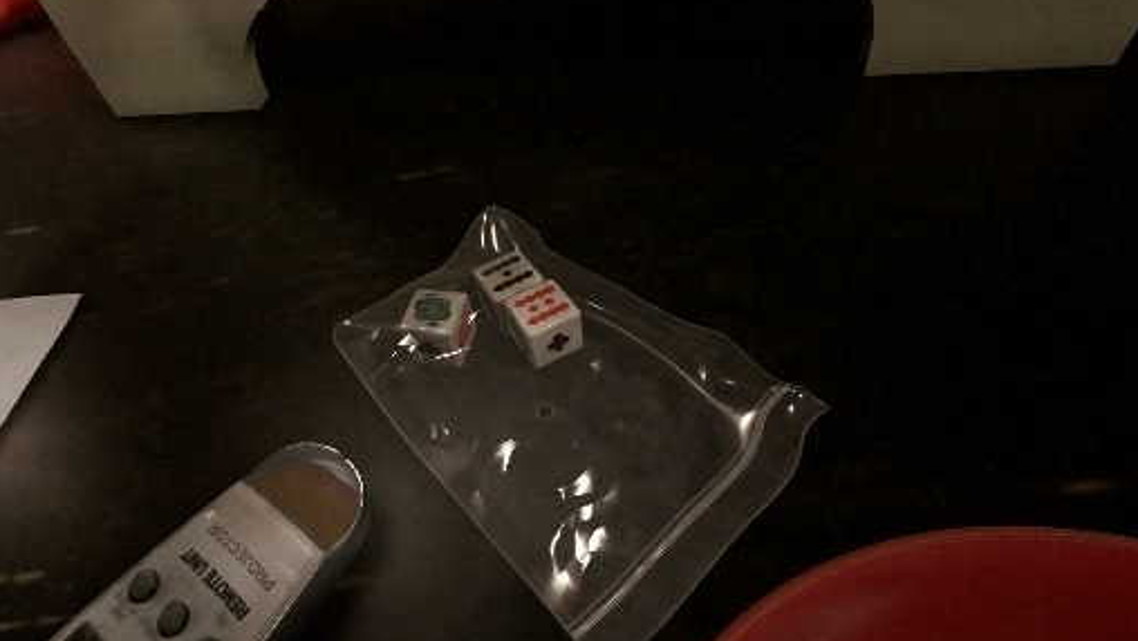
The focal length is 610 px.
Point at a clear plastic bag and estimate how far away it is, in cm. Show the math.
Pixel: (514, 377)
Edge pixels: (422, 278), (727, 546)
Size in the image = sqrt((727 - 422)^2 + (546 - 278)^2) = 406 px
Real size: about 10.3 cm
Depth = focal length * real size / size in the image = 610 * 10.3 / 406 = 15.5 cm
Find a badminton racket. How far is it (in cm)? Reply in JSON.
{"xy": [21, 5], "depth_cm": 39.4}
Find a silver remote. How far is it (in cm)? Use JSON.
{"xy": [207, 619], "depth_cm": 12.6}
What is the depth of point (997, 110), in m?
0.209
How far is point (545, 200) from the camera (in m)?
0.217
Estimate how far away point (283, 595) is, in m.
0.129
